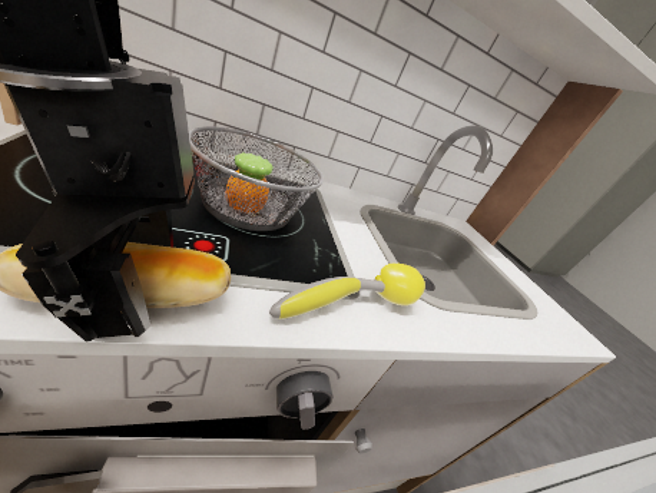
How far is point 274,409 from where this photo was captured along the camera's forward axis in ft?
0.733

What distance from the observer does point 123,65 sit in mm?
110

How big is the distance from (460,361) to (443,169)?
1.097 feet

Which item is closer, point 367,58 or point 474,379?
point 474,379

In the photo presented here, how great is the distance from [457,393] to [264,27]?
1.482 feet

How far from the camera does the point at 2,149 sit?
8.61 inches

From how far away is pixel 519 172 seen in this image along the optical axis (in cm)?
46.4

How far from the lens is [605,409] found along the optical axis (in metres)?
1.067

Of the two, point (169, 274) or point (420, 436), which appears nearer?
point (169, 274)

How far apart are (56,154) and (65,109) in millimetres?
17

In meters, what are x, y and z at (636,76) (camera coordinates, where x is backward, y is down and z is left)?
(-0.300, -0.190, -0.347)

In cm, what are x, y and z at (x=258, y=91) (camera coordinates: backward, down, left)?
(-34.3, -19.6, 8.7)

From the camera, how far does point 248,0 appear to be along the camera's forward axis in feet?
0.954

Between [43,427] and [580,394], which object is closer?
[43,427]

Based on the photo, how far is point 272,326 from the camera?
18.1 cm

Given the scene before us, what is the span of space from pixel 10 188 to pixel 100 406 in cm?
16.0

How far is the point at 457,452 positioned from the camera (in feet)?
1.484
